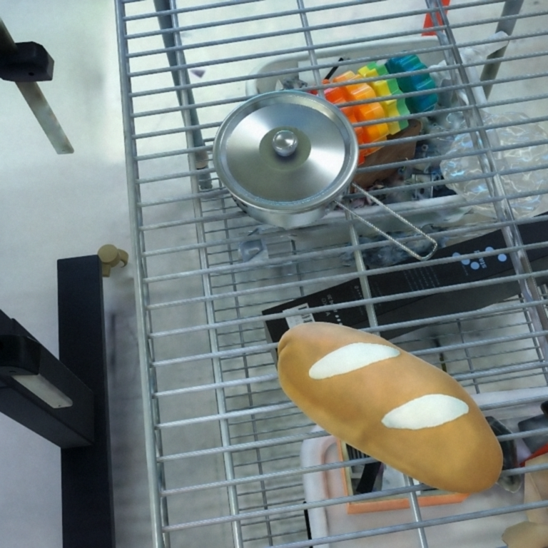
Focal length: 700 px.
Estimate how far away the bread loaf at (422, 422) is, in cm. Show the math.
Physical size ≈ 14.1 cm
Edge pixels: (278, 344), (502, 465)
Size in pixels = √((502 - 278)² + (465 - 344)²) = 255 px
Distance = focal length × physical size / size in pixels = 700 × 14.1 / 255 = 38.7 cm
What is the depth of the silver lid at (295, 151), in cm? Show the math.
Physical size ≈ 9.8 cm
Edge pixels: (212, 151), (358, 151)
Size in pixels = 358 - 212 = 146 px
Distance = focal length × physical size / size in pixels = 700 × 9.8 / 146 = 47.0 cm
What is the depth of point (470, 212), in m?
1.124
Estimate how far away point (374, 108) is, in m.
0.966
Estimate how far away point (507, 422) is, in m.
0.849
